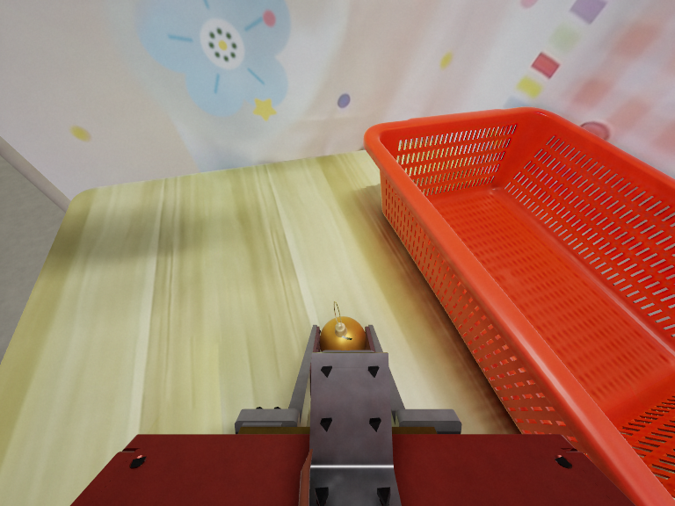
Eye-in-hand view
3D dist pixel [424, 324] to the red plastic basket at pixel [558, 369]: 12.4 centimetres
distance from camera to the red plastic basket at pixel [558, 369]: 12.1 centimetres
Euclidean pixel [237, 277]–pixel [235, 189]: 15.0 centimetres
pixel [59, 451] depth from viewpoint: 17.1 centimetres
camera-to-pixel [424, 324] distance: 24.2 centimetres
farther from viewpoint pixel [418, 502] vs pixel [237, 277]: pixel [237, 277]
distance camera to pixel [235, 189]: 34.9 centimetres
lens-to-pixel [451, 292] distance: 21.5 centimetres
